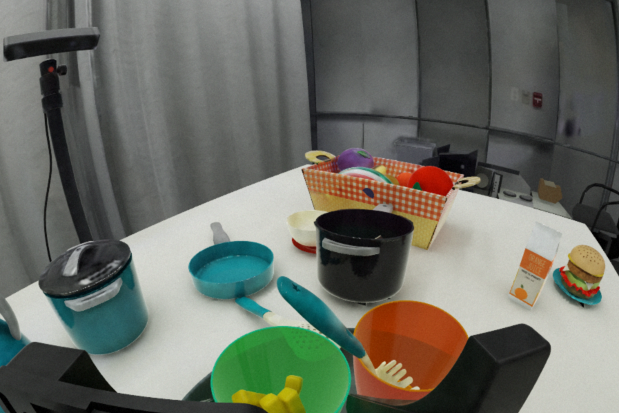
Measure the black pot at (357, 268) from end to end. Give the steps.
True size ≈ 10.4 cm
Opposite edges: (316, 256), (409, 251)
Size in the image = √((409 − 316)² + (256 − 251)²) = 93 px
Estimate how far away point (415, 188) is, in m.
0.43
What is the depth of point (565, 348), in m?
0.20
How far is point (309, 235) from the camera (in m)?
0.42
